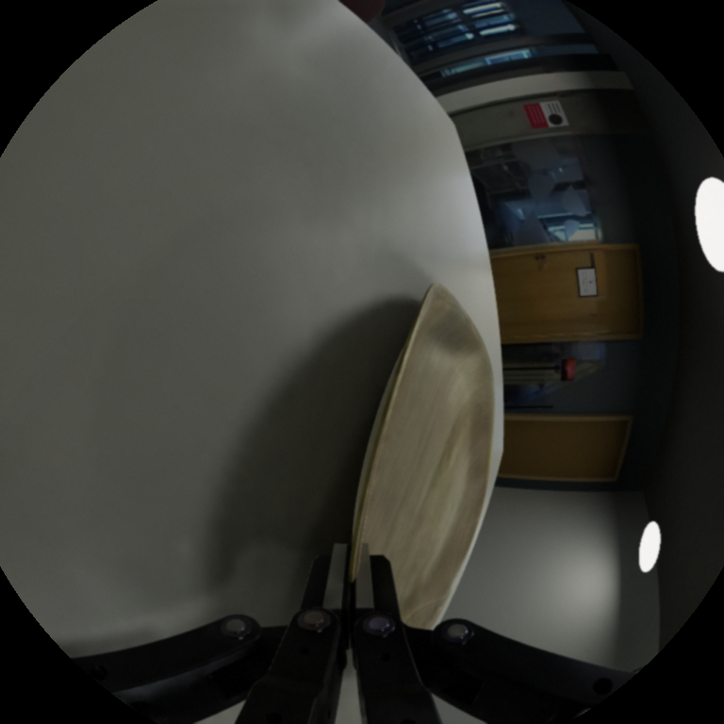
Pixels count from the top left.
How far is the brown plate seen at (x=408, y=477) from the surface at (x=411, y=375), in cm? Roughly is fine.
6 centimetres
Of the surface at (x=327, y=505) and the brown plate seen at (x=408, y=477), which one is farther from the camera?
The brown plate seen at (x=408, y=477)
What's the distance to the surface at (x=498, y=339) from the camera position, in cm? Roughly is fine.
51 centimetres
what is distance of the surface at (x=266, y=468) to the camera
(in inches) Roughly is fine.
3 inches
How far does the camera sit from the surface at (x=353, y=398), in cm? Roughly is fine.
12 centimetres
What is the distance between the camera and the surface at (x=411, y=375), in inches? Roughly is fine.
6 inches
